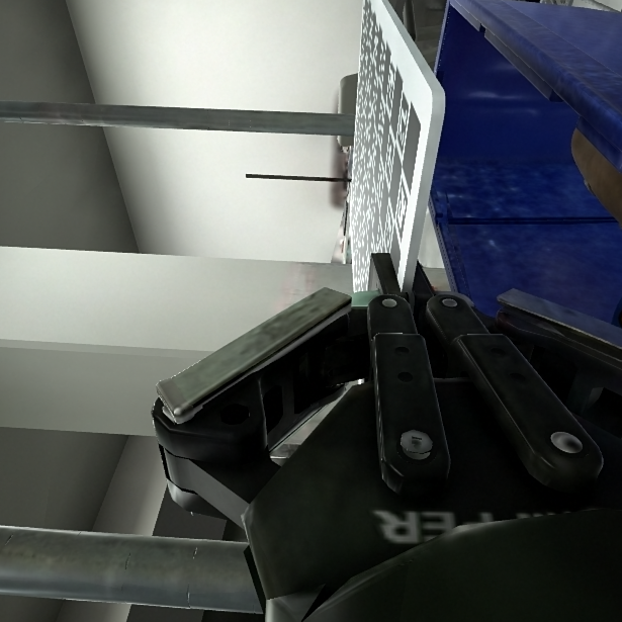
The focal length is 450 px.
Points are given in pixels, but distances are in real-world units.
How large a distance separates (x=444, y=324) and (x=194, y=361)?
1971 millimetres

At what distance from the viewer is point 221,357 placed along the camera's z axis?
3.88 inches

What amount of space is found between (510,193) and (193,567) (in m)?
0.336

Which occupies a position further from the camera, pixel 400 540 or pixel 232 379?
pixel 232 379

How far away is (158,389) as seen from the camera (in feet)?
0.298

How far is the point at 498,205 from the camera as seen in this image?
346mm

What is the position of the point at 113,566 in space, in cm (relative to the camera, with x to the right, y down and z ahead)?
(-7.9, 10.3, 18.3)

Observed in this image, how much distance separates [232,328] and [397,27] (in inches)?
77.68

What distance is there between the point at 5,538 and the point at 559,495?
8.43 inches

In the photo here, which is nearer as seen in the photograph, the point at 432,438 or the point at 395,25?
the point at 432,438

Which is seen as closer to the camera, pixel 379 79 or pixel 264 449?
pixel 264 449

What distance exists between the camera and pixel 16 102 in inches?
21.91

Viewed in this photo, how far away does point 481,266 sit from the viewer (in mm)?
292

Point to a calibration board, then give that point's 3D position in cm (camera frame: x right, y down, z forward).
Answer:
(392, 77), at (3.1, -8.8, 16.9)

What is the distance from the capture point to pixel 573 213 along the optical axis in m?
0.334

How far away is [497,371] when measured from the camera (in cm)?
9.4

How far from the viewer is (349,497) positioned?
2.97 inches

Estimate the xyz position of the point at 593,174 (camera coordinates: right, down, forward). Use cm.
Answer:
(16.6, -8.0, 26.4)
